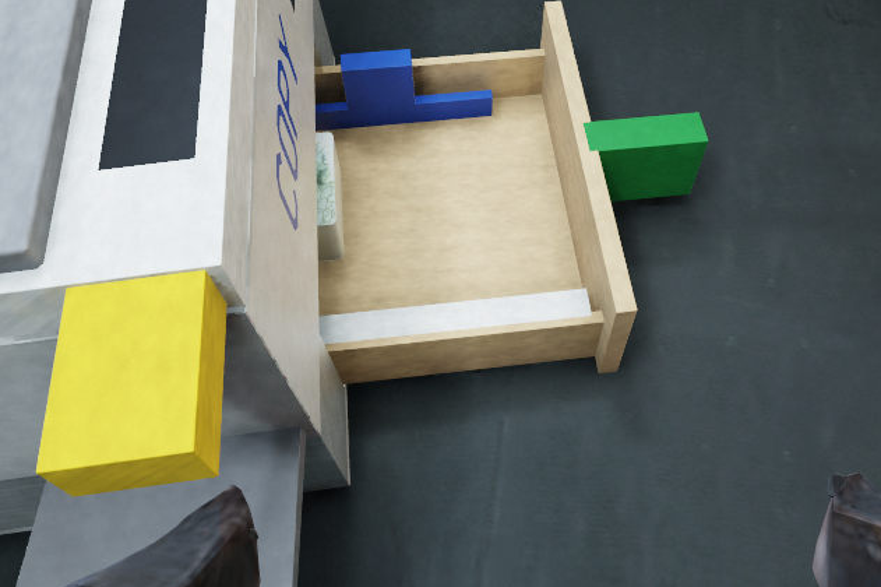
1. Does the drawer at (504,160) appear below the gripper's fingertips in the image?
no
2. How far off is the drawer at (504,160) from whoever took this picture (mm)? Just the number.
315
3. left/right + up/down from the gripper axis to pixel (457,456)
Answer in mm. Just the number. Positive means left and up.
[+15, -105]
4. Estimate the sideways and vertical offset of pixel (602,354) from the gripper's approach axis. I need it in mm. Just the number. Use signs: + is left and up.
[-28, -80]
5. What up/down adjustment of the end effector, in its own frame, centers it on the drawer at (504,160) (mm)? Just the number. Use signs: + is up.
-47
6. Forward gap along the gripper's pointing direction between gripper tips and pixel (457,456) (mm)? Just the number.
129
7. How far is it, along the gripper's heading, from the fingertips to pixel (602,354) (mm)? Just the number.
144
